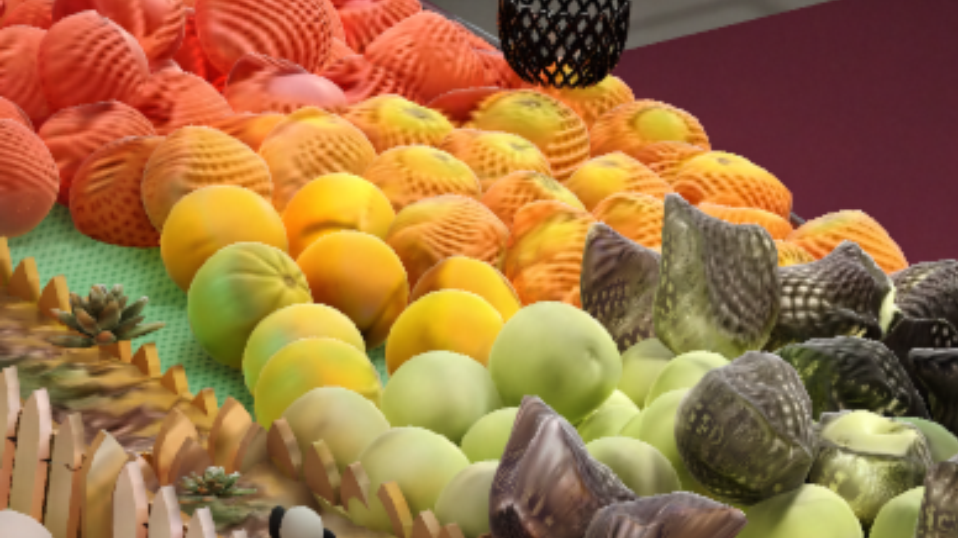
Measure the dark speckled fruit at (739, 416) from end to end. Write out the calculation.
Physical size ≈ 8.8 cm
Edges: (716, 368), (776, 495)
Size in pixels = √((776 - 716)² + (495 - 368)²) = 140 px
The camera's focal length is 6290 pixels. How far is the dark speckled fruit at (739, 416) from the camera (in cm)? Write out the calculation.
Distance = focal length × physical size / size in pixels = 6290 × 8.8 / 140 = 395.4 cm
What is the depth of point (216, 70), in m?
4.57
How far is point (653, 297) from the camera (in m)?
4.09
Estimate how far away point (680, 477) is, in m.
3.83
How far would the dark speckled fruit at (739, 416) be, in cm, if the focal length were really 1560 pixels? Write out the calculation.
Distance = focal length × physical size / size in pixels = 1560 × 8.8 / 140 = 98.1 cm
